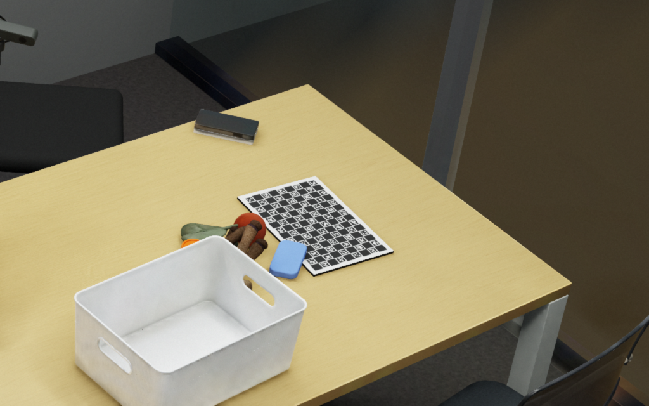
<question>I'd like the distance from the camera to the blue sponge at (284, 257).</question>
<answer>Around 4.29 metres</answer>
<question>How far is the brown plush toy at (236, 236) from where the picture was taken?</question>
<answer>Around 4.25 metres</answer>
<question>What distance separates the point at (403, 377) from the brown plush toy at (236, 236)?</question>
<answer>Around 1.51 metres</answer>
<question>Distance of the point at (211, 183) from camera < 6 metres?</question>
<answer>Yes</answer>
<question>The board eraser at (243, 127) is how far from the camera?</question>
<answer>Around 4.67 metres</answer>
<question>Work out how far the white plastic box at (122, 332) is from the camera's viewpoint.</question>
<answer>Around 4.00 metres</answer>
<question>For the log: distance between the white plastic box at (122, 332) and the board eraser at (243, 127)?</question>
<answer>Around 0.83 metres</answer>
